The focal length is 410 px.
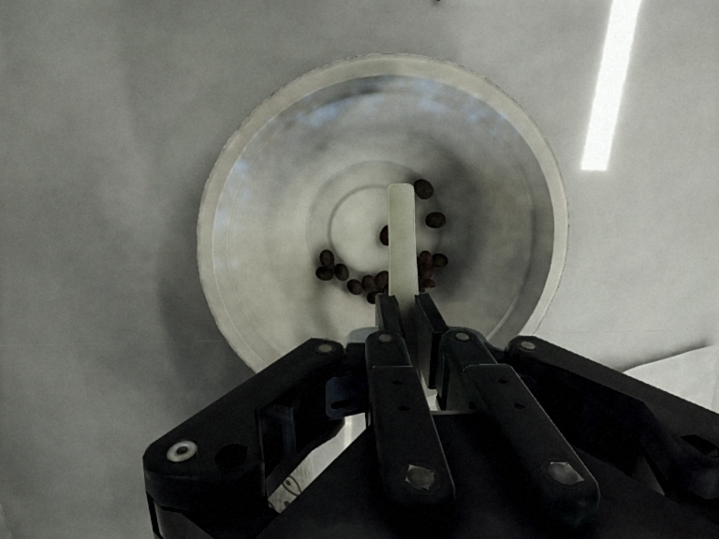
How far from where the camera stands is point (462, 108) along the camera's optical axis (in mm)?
162

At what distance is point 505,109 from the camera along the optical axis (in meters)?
0.154

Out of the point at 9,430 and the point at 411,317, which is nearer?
the point at 411,317

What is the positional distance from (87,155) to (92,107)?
0.076 feet

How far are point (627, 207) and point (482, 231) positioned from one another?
0.087 meters

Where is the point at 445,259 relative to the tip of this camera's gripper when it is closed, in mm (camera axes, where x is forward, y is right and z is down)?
(52, 30, -24)

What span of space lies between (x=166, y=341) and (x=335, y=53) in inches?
7.02

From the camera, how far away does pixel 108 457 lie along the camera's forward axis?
25.7 cm

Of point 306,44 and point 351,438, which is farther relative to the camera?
point 351,438

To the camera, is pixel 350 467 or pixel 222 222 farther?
pixel 222 222

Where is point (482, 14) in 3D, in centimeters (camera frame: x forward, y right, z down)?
(19.2, 5.8, -11.9)

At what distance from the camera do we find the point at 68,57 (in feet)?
0.609

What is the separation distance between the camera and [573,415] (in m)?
0.118

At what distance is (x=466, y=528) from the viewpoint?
67 mm

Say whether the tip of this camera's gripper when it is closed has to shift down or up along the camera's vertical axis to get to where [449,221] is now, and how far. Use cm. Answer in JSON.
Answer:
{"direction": "up", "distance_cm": 4.4}

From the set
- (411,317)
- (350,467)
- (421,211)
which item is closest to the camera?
(350,467)

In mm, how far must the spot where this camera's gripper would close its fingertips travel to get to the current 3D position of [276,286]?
72

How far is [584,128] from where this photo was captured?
0.697 ft

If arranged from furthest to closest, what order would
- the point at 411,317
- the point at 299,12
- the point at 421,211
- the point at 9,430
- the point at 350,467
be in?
the point at 9,430
the point at 421,211
the point at 299,12
the point at 411,317
the point at 350,467

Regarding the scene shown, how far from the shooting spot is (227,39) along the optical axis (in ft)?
0.616

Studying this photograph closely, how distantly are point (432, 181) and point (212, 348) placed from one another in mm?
156

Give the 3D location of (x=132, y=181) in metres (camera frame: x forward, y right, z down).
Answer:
(0.205, -0.113, -0.044)

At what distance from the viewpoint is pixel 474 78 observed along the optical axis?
14.9 centimetres

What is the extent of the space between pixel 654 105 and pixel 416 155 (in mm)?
126

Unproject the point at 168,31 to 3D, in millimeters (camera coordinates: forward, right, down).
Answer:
(185, -86, -107)

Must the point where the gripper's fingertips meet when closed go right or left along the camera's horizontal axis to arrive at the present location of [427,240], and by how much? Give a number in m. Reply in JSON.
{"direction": "right", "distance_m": 0.020}

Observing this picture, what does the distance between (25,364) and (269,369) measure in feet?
0.687
